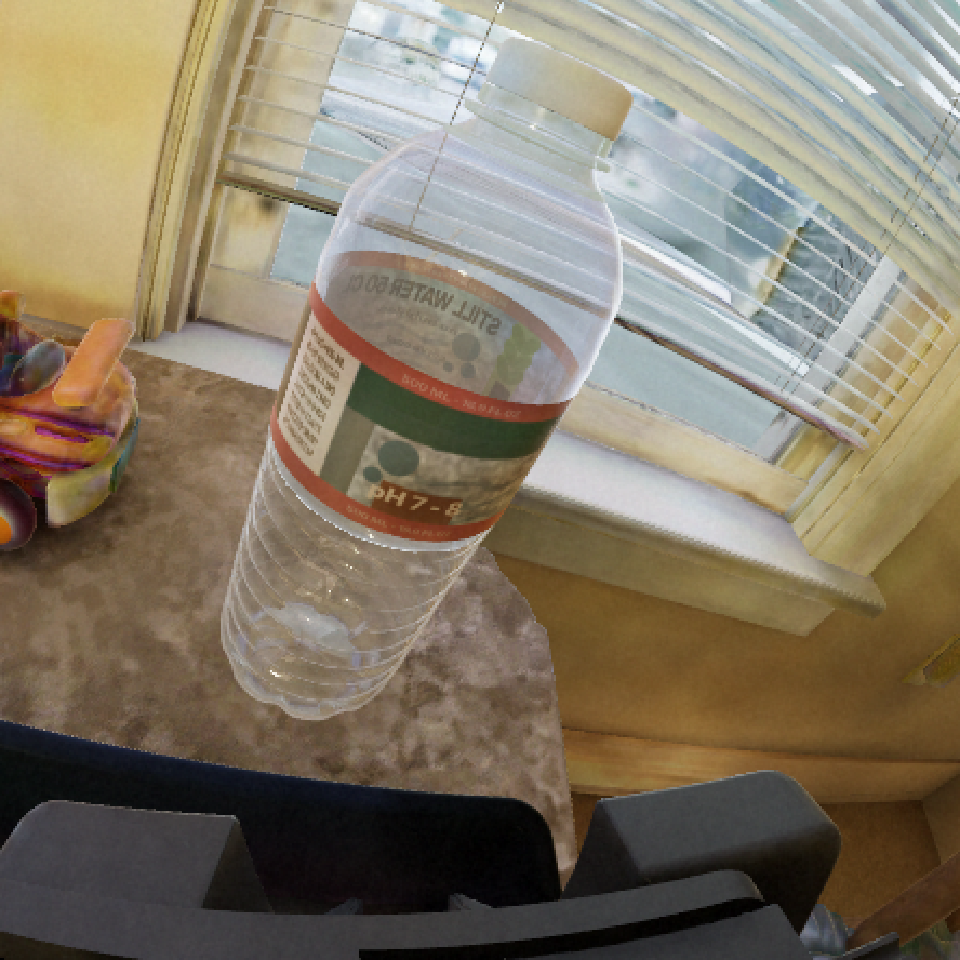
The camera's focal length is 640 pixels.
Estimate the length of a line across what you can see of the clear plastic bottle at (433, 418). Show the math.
True size ≈ 5.7 cm
Endpoints: (290, 355), (533, 463)
Size in the image = √((533 − 290)² + (463 − 355)²) = 266 px
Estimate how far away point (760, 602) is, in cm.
55.6
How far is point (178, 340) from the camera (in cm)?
41.9
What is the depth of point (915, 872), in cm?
92.1
